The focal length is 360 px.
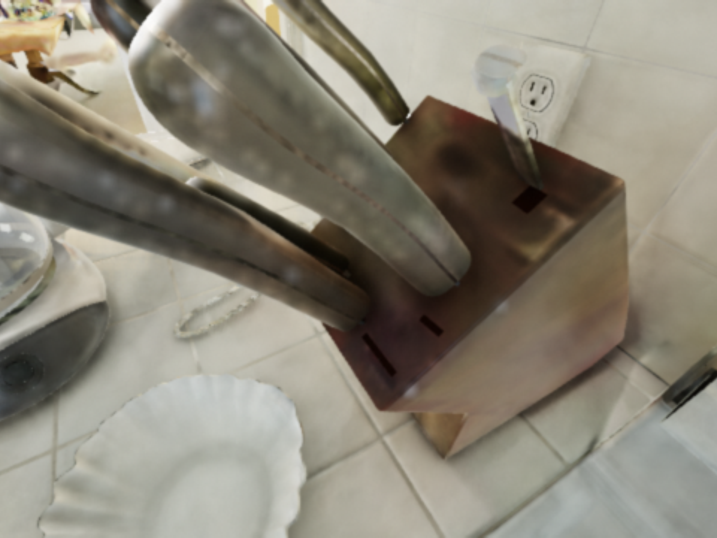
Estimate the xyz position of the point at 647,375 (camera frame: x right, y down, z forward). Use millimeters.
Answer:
(260, 96, 334)

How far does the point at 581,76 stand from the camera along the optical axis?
0.992ft

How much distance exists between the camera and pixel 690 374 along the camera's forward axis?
237mm

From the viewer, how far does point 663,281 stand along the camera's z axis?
0.994ft

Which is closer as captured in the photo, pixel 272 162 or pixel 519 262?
pixel 272 162

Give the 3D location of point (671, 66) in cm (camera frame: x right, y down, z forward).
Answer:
(21.5, -14.0, 25.6)

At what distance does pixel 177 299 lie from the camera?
377 millimetres

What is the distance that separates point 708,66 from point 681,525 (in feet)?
0.990

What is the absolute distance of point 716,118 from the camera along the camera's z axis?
0.805ft

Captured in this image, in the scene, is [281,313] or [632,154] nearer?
[632,154]

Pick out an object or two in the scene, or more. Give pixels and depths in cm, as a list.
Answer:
- kitchen appliance (76, 325): 30.6 cm

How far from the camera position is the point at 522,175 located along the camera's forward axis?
0.439 ft

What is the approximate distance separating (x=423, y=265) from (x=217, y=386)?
0.201 meters

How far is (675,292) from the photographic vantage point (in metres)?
0.298

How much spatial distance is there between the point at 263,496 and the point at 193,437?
0.068 metres

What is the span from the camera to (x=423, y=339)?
13.9 cm

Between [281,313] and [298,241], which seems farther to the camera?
[281,313]

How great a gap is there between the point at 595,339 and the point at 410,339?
186mm
